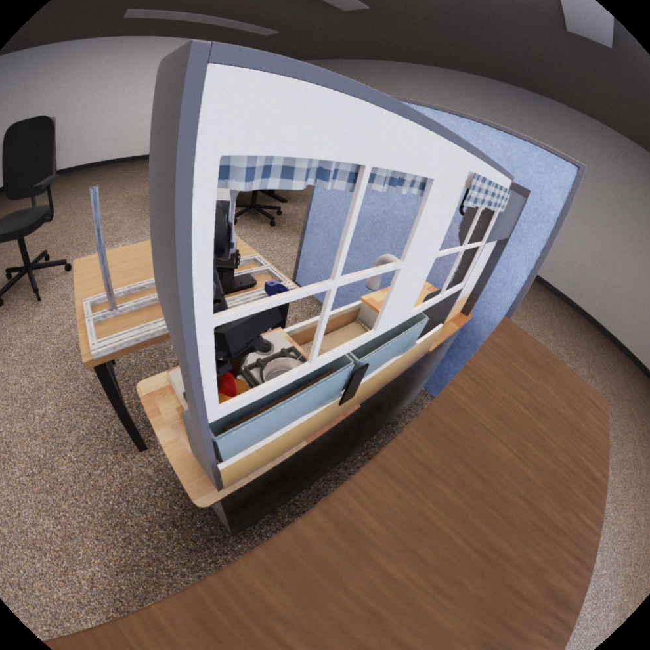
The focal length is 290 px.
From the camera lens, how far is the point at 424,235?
349 mm

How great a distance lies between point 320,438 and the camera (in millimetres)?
588

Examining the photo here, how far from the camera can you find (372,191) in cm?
125.1

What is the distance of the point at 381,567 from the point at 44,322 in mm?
1885

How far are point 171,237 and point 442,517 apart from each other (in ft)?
1.35

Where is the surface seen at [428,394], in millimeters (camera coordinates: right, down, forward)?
(530, 355, 1406)

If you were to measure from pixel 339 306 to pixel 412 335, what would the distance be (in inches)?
42.30

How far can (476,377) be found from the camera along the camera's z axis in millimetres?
529

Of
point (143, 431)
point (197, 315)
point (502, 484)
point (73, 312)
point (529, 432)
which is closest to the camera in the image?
point (197, 315)

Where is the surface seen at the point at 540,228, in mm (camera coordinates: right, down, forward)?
(750, -333, 783)

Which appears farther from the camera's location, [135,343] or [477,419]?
[135,343]

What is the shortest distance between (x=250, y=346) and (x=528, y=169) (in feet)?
3.43

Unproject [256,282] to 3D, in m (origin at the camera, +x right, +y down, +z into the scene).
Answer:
(-0.206, -0.127, 0.852)

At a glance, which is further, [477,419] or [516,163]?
[516,163]

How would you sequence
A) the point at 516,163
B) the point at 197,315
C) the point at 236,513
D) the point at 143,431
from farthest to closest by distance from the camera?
the point at 143,431 → the point at 516,163 → the point at 236,513 → the point at 197,315

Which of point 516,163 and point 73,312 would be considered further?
point 73,312

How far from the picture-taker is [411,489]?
0.33 metres

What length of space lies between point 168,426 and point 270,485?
26.3 cm

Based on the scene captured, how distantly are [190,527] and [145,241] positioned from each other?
1.03m

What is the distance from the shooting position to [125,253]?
2.806 ft

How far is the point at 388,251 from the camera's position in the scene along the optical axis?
4.276 ft

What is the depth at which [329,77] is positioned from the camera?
13.4 cm

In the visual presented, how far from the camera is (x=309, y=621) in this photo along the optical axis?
18.2cm
